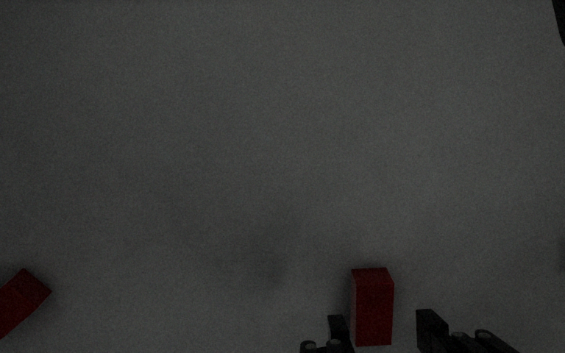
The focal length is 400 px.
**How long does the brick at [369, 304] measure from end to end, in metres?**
Maybe 0.042 m.

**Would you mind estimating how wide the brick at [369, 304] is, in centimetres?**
Around 2.3 cm across.

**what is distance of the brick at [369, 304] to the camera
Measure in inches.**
The depth is 8.2 in.

